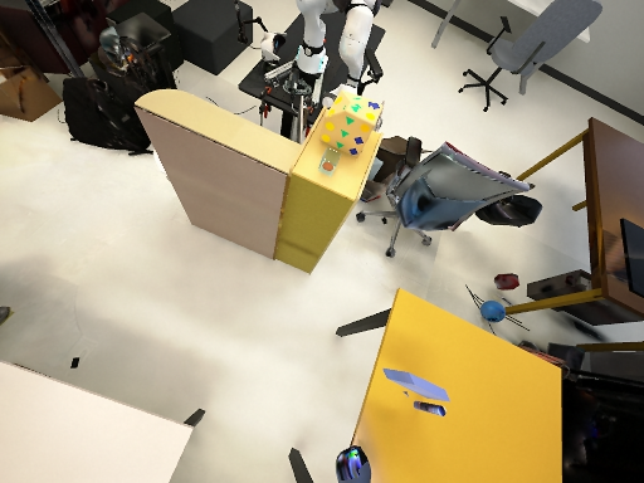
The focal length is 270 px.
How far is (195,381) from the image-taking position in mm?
1521

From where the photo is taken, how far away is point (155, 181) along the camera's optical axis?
193.2cm

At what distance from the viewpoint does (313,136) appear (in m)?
1.089

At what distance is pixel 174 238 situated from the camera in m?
1.805

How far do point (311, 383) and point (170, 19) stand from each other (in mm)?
2858

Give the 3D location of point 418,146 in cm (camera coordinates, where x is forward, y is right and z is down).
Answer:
(155.8, 55.8, -55.1)

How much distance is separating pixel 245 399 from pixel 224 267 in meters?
0.808

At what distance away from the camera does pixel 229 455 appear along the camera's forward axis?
142.7cm

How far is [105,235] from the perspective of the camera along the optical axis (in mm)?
1716

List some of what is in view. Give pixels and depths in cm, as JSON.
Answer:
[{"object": "glass", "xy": [327, 162], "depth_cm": 96.6}, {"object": "backpack", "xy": [83, 112], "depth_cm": 173.7}, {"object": "office chair", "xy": [448, 180], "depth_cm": 142.1}, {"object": "bag", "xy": [135, 87], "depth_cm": 169.1}]

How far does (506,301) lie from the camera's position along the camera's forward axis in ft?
7.206

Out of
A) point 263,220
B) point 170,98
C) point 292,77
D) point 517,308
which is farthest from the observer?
point 517,308

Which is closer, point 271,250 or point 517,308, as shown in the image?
point 271,250

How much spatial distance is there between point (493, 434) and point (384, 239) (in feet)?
4.753

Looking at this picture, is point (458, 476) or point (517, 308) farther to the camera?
point (517, 308)

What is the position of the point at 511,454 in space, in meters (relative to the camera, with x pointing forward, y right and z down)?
(0.858, 0.605, 0.681)

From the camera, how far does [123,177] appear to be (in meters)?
1.891

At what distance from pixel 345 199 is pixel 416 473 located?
891 mm
